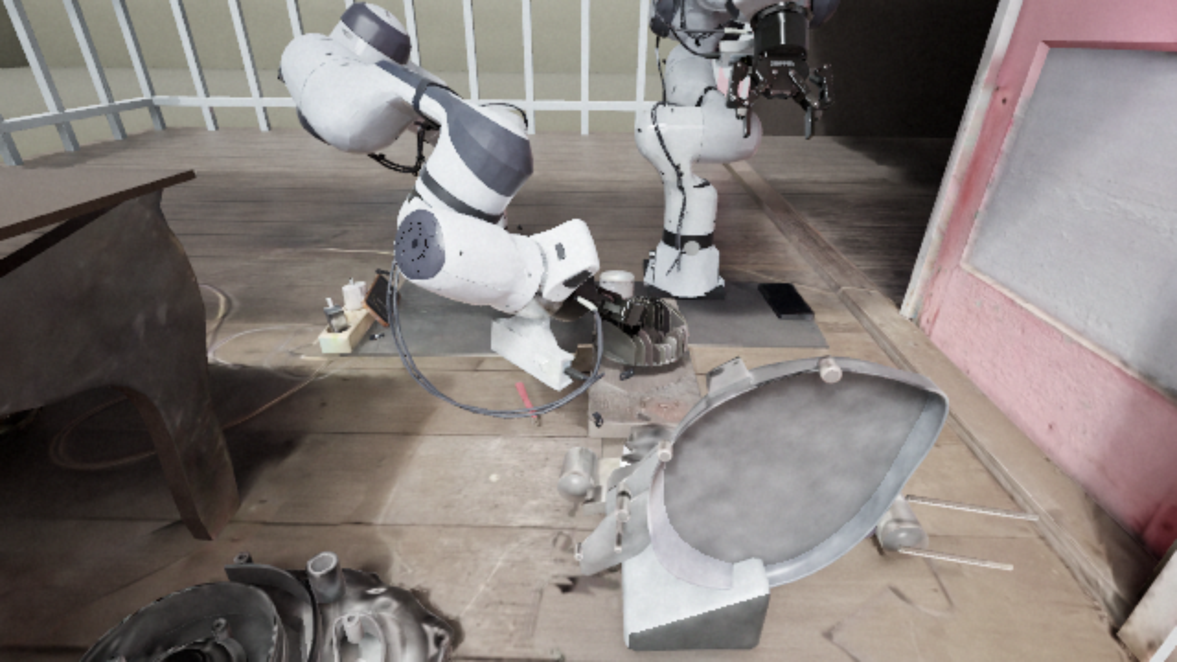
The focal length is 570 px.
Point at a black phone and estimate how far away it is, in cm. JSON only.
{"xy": [797, 308], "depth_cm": 121.2}
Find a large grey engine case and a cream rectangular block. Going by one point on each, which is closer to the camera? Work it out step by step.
Large grey engine case: at (848, 444), depth ≈ 48.6 cm
Cream rectangular block: at (361, 324), depth ≈ 110.3 cm
Depths: 48.6 < 110.3
Answer: large grey engine case
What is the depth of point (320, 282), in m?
1.362
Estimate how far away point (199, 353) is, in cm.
64.6
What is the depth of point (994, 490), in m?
0.770
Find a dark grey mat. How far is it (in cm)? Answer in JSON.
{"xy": [714, 326], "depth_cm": 116.7}
